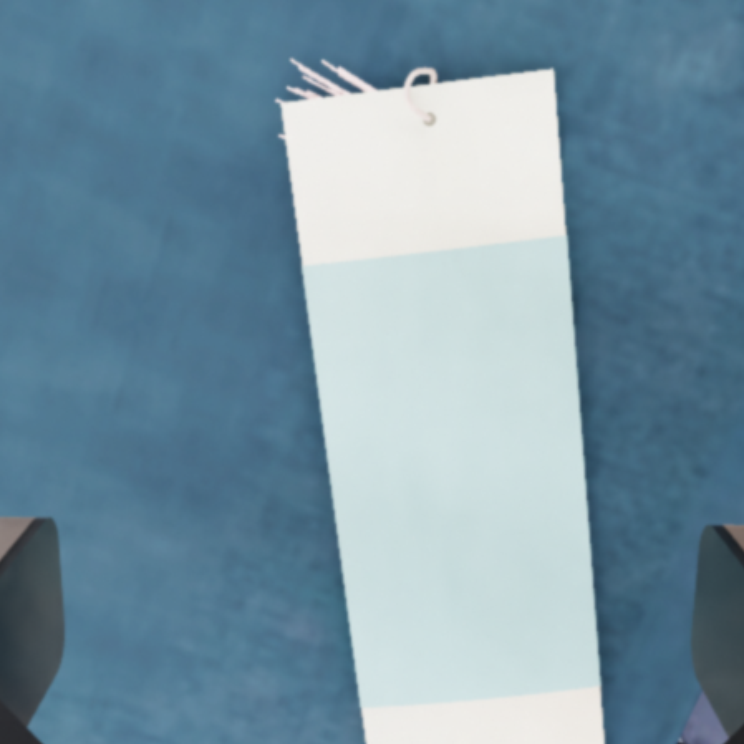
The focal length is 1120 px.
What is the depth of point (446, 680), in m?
0.318
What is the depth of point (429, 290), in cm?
29.1
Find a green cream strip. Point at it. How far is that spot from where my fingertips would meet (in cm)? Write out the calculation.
Where the fingertips would meet: at (377, 569), depth ≈ 15.6 cm
Green cream strip: at (489, 338), depth ≈ 29.4 cm
Forward = object depth - fingertip depth = 29.4 - 15.6 = 13.8 cm
Right of the fingertips ≈ 3.2 cm
Down from the fingertips ≈ -3.9 cm
Straight-line distance = sqrt(forward^2 + right^2 + down^2) = sqrt(13.8^2 + 3.2^2 + (-3.9)^2) = 14.7 cm
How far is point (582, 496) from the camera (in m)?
0.305
